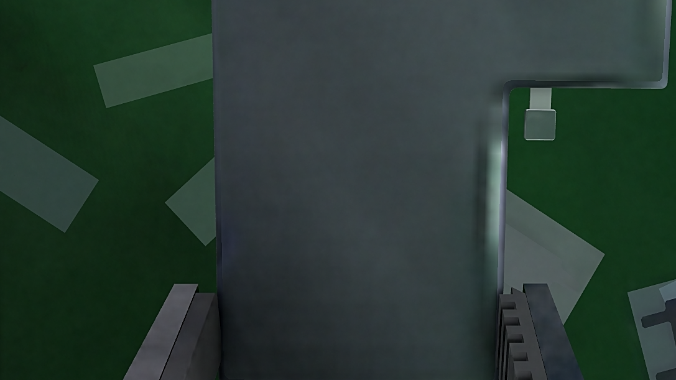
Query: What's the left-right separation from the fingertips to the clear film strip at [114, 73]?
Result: 9.3 centimetres left, roughly.
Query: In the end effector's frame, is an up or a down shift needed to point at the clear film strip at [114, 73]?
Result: It's down in the gripper's frame.
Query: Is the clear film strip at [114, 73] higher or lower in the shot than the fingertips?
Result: The clear film strip at [114, 73] is higher in the shot.
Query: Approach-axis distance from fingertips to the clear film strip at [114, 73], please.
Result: 17.6 centimetres from the fingertips.
